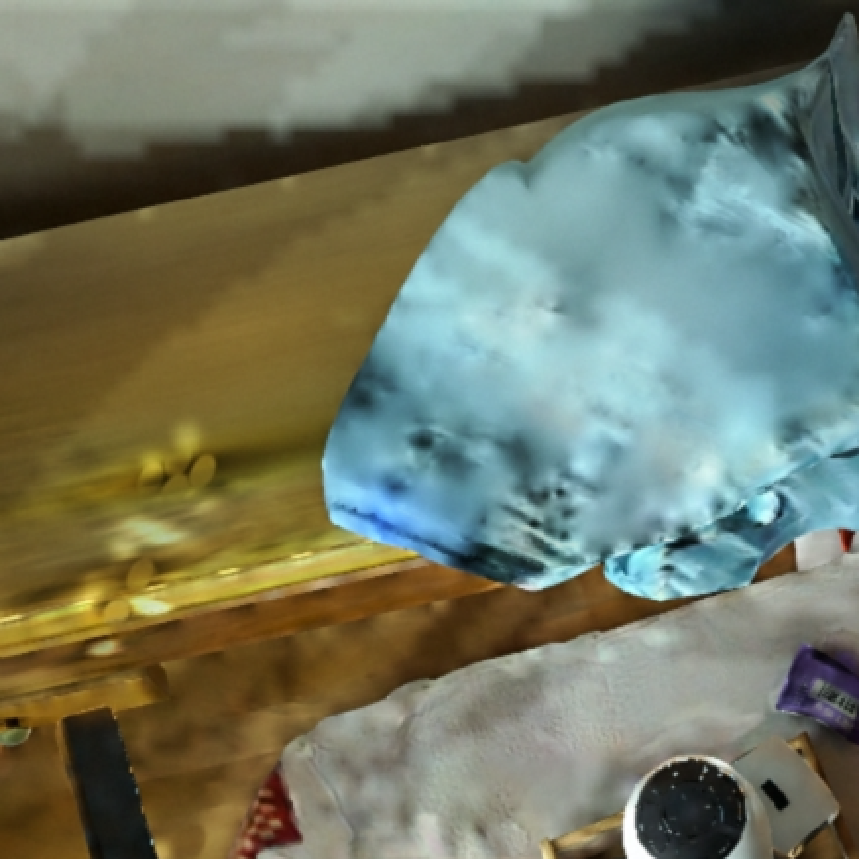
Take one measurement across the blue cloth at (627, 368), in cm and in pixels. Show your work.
Actual span ≈ 28.3 cm
Edges: (547, 141), (707, 593)
Span in pixels = √((707 - 547)² + (593 - 141)²) = 479 px
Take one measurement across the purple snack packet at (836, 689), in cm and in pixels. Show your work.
Actual span ≈ 4.2 cm
Edges: (820, 723), (848, 668)
Span in pixels = √((848 - 820)² + (723 - 668)²) = 62 px
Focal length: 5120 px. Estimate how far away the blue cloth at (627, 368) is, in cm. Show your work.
Distance = focal length × actual span / span in pixels = 5120 × 28.3 / 479 = 302.5 cm
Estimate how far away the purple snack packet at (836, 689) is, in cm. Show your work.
Distance = focal length × actual span / span in pixels = 5120 × 4.2 / 62 = 346.8 cm
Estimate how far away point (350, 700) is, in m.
3.469
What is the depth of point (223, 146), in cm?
315.4
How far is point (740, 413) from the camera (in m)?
2.969
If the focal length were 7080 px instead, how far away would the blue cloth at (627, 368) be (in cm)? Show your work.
Distance = focal length × actual span / span in pixels = 7080 × 28.3 / 479 = 418.3 cm
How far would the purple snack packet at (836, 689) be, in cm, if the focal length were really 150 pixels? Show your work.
Distance = focal length × actual span / span in pixels = 150 × 4.2 / 62 = 10.2 cm
